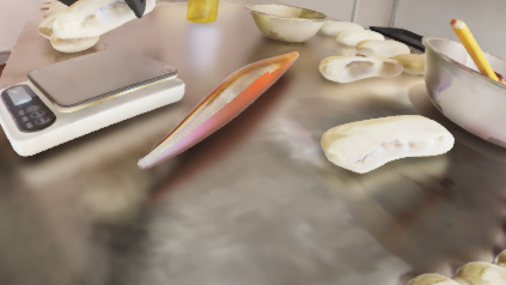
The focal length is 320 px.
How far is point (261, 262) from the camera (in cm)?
16.3
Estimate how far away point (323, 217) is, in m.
0.197
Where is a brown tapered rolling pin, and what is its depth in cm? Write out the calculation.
Pixel: (217, 114)
Opposite edges: (206, 95), (229, 121)
Size in the image = sqrt((229 - 206)**2 + (121 - 95)**2) = 35 px
Actual size ~ 2.9 cm
Distance = focal length * actual size / size in the image = 320 * 2.9 / 35 = 26.5 cm
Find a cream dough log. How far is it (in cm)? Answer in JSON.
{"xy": [97, 23], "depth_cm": 21.8}
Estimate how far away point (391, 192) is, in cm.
22.2
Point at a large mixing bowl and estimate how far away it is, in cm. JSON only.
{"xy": [497, 109], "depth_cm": 27.0}
